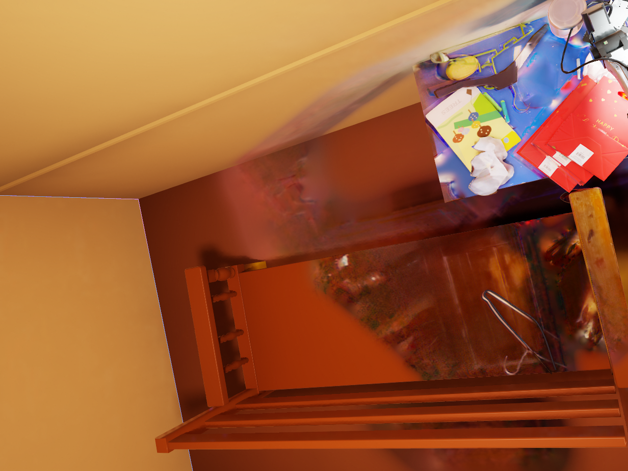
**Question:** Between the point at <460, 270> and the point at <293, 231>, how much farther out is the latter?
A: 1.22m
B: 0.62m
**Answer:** B: 0.62m

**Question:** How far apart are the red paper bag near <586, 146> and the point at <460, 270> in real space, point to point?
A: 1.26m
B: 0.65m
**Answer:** B: 0.65m

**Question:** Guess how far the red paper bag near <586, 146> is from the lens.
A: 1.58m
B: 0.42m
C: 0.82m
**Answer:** A: 1.58m

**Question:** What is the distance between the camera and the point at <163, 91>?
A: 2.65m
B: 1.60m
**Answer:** B: 1.60m

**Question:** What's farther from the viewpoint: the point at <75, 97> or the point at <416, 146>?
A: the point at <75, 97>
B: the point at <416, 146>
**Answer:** B: the point at <416, 146>

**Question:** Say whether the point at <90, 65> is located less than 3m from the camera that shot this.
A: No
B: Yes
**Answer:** B: Yes

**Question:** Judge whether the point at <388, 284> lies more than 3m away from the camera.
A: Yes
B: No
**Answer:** B: No

